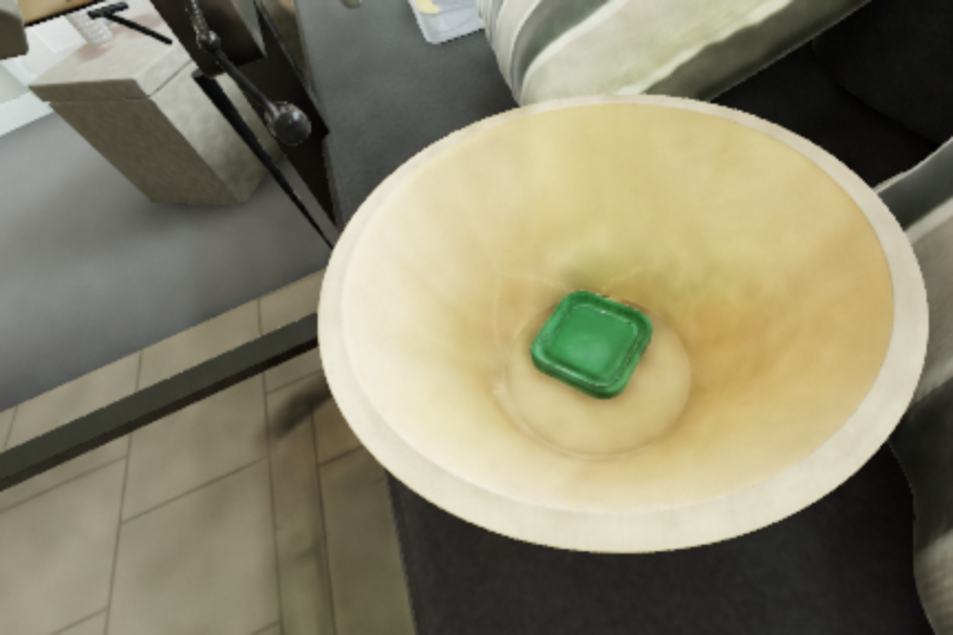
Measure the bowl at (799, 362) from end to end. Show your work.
True size ≈ 29.1 cm
Edge pixels: (318, 324), (928, 324)
Size in pixels = 928 − 318 = 610 px
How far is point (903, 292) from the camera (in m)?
0.215
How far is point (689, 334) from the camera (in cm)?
36.6
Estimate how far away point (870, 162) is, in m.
0.463
